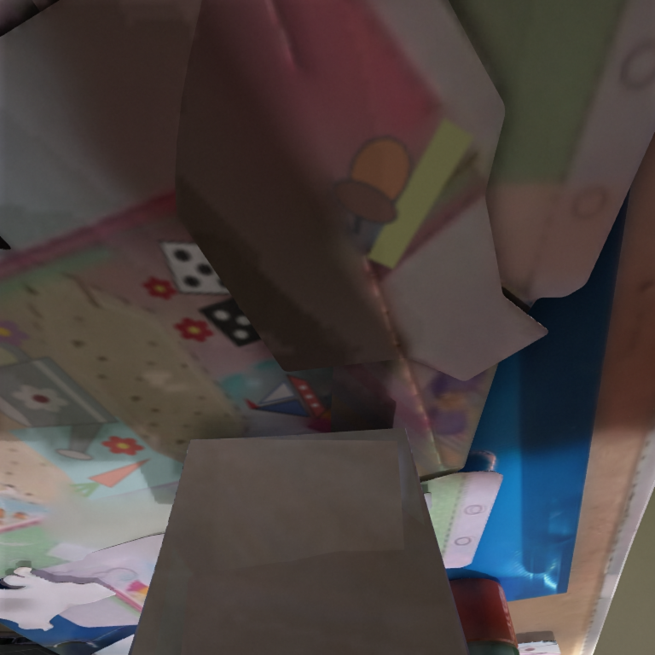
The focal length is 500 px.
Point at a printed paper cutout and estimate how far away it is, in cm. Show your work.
Location: (373, 191)
Endpoints: (175, 190), (485, 190)
Apparent size = 485 − 175 = 310 px
True size ≈ 4.7 cm
Distance from the camera = focal length × true size ÷ apparent size = 500 × 4.7 ÷ 310 = 7.6 cm
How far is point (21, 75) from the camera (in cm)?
6.2
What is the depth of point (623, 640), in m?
1.346
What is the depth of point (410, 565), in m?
0.090
